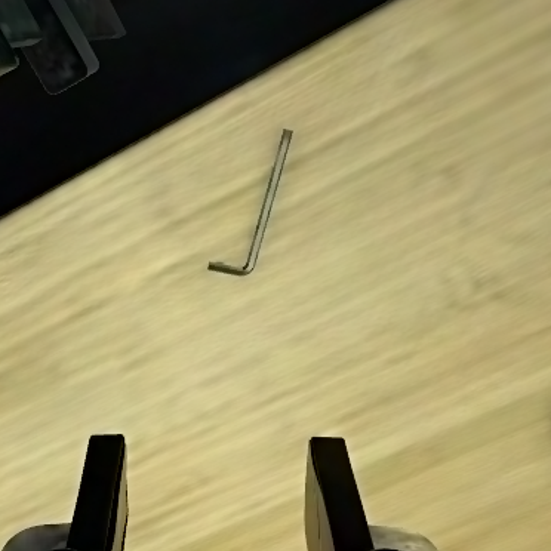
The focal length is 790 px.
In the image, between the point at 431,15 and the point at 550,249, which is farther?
the point at 550,249

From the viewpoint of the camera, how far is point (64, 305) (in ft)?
0.975

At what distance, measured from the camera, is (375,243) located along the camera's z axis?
29.7 cm

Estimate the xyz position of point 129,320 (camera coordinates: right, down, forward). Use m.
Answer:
(-0.056, 0.017, 0.300)

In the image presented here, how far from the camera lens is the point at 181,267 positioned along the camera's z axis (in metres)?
0.296

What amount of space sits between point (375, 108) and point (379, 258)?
0.054 meters

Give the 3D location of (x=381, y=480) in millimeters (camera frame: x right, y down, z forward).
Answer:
(43, 85, 326)

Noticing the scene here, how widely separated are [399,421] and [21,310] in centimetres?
15.5

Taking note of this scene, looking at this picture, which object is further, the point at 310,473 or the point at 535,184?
the point at 535,184

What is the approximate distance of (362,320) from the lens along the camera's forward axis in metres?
0.306

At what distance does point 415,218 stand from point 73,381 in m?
0.145

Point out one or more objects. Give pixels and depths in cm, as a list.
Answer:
- hex key [227, 270]: 29.4 cm

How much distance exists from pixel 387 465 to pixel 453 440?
0.028m

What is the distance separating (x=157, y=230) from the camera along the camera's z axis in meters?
0.291

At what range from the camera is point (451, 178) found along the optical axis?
0.292 m

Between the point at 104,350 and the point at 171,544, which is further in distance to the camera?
the point at 171,544

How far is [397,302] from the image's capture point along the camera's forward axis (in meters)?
0.304

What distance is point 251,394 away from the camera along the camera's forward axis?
1.024 feet
